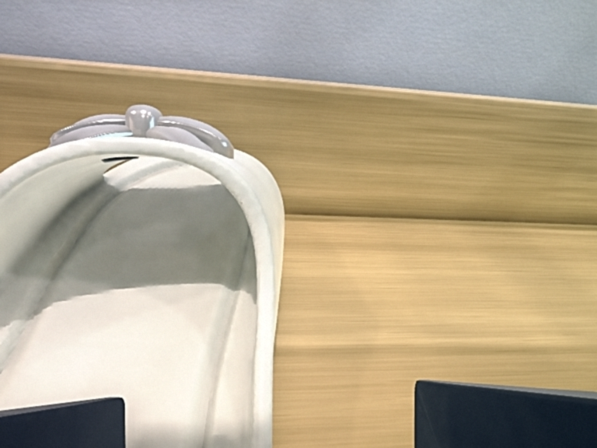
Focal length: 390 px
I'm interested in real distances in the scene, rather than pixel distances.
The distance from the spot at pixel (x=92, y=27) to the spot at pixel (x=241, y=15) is 8.4 cm.
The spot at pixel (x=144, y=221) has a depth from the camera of 16.9 cm.
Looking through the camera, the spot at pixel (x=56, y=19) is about 21.6 cm away.
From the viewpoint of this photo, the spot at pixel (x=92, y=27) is 22.0 cm away.
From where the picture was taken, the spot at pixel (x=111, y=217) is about 16.7 cm away.
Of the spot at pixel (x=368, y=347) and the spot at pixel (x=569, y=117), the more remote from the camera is the spot at pixel (x=569, y=117).
